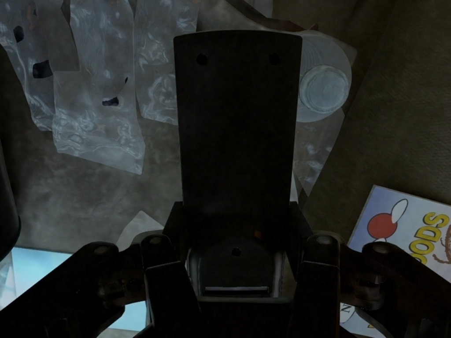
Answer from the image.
**What's the left-right and up-down distance between where the gripper is pointing and the clear plastic bag near [92, 116]? A rough figure will do. Use a full sentence.**
In the plane at right angles to the fingers, the tool must move to align with the clear plastic bag near [92, 116] by 0.14 meters to the left and 0.02 meters up.

**how far is the clear plastic bag near [92, 116] in front of gripper along the direction its pointing
A rough figure will do. Use a full sentence.**
Projected onto the approach axis, the distance from the fingertips to the clear plastic bag near [92, 116] comes to 0.19 meters.

